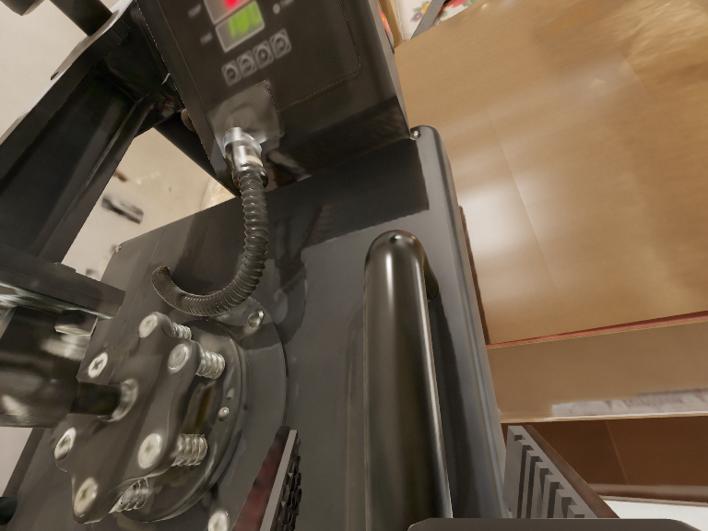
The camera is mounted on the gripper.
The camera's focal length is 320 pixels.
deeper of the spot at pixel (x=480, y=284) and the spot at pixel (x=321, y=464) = spot at pixel (x=480, y=284)
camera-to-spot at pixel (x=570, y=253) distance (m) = 0.217
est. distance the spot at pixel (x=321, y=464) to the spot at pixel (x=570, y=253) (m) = 0.205
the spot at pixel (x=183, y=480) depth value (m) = 0.178
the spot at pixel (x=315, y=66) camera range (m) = 0.184
